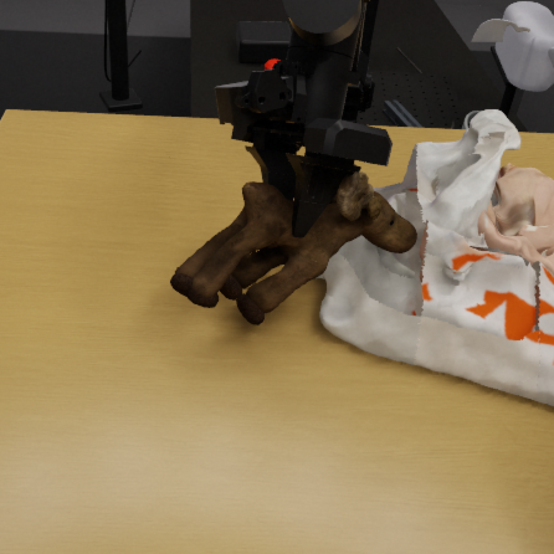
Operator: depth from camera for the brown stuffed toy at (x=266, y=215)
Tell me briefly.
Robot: It's roughly 628 mm from the lens.
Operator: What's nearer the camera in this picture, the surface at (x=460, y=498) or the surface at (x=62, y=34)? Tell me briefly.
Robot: The surface at (x=460, y=498) sits closer.
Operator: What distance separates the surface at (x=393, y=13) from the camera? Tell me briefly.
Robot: Estimated at 1815 mm.
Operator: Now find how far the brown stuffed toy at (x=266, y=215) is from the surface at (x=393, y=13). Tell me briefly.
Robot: Around 1354 mm.
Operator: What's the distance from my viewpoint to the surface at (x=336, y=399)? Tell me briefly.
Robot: The depth is 616 mm.
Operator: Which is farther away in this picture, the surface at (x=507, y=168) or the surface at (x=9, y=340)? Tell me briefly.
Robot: The surface at (x=507, y=168) is further away.
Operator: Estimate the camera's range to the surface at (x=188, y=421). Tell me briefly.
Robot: It's about 581 mm away.
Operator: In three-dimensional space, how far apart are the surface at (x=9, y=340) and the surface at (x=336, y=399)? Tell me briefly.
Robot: Looks like 290 mm.
